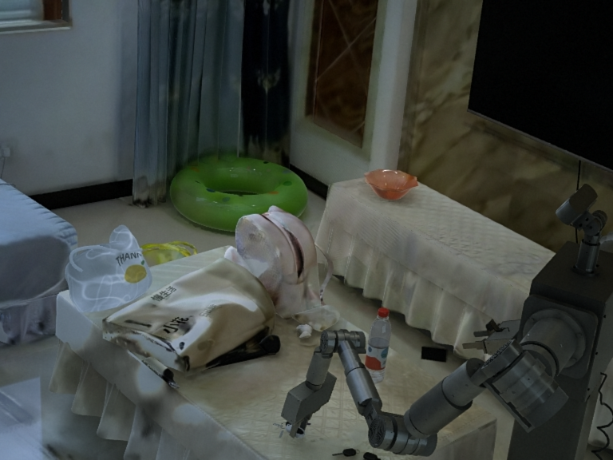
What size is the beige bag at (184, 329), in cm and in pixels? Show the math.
Physical size ≈ 44.0 cm
Opposite edges: (139, 354), (264, 286)
Size in pixels = √((264 − 139)² + (354 − 286)²) = 142 px
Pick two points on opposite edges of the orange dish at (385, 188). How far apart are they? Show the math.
Physical size ≈ 20.4 cm
Opposite edges: (366, 182), (416, 186)
Size in pixels = √((416 − 366)² + (186 − 182)²) = 50 px
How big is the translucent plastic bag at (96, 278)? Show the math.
Physical size ≈ 25.6 cm
Opposite edges: (69, 293), (142, 254)
Size in pixels = √((142 − 69)² + (293 − 254)²) = 83 px
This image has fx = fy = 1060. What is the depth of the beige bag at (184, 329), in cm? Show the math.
Distance = focal length × physical size / size in pixels = 1060 × 44.0 / 142 = 328.5 cm
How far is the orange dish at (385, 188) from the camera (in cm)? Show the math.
Distance = focal length × physical size / size in pixels = 1060 × 20.4 / 50 = 432.5 cm
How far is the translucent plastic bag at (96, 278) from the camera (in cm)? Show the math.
Distance = focal length × physical size / size in pixels = 1060 × 25.6 / 83 = 326.9 cm
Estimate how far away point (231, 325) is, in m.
3.11
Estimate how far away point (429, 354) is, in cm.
405.6
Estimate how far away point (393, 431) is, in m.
2.35
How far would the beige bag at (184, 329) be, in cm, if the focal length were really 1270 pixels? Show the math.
Distance = focal length × physical size / size in pixels = 1270 × 44.0 / 142 = 393.5 cm
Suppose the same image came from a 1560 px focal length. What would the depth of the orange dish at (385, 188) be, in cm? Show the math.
Distance = focal length × physical size / size in pixels = 1560 × 20.4 / 50 = 636.5 cm
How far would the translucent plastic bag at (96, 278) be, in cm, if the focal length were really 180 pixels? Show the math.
Distance = focal length × physical size / size in pixels = 180 × 25.6 / 83 = 55.5 cm
